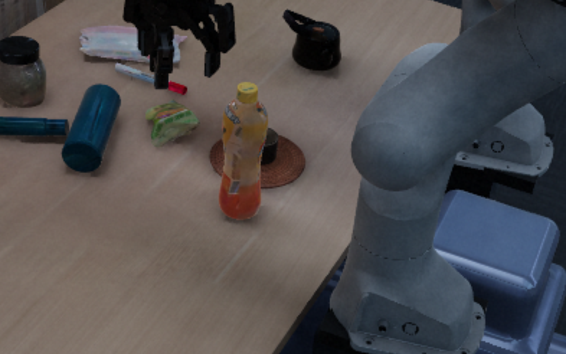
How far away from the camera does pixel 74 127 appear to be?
1706mm

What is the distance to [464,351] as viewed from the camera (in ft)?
4.630

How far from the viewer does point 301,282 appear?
1534mm

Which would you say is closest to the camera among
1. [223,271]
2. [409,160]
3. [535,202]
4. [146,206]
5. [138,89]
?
[409,160]

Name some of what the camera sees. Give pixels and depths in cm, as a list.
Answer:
- teal cylinder (107, 104): 176.5 cm
- black kettle (320, 55): 199.1 cm
- glass jar (20, 78): 179.9 cm
- drink bottle (234, 187): 159.8 cm
- green snack bag (166, 123): 178.6 cm

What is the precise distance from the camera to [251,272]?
1.543m

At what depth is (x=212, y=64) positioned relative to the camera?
1370 mm

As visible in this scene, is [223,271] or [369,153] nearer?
[369,153]

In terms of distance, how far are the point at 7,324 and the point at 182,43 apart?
2.628 feet

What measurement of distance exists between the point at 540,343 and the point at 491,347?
3.28 inches

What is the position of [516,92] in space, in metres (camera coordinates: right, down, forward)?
(0.261, -0.095, 1.153)

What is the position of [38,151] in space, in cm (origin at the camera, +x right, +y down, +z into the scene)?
(-39.4, -4.0, 173.9)

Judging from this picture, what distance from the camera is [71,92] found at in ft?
6.189

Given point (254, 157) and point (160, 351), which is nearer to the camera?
point (160, 351)

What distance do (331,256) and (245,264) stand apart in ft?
0.438

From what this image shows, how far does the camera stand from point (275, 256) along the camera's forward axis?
1576 millimetres

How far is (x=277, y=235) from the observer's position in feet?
5.307

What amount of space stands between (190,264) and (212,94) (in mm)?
468
